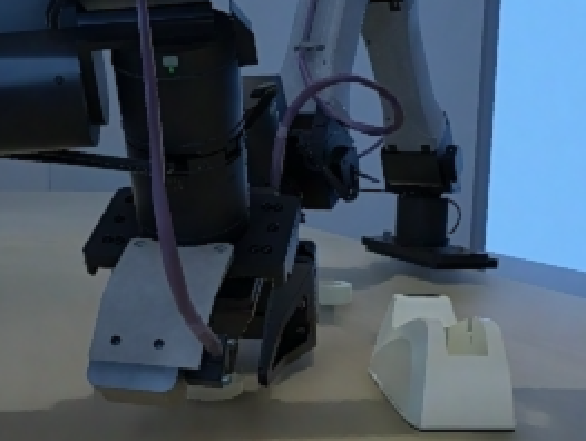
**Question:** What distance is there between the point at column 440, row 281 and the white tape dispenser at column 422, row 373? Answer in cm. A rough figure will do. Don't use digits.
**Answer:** Fifty-three centimetres.

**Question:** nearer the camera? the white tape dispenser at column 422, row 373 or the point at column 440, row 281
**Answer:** The white tape dispenser at column 422, row 373.

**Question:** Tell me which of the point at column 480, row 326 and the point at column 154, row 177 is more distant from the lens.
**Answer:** The point at column 480, row 326.

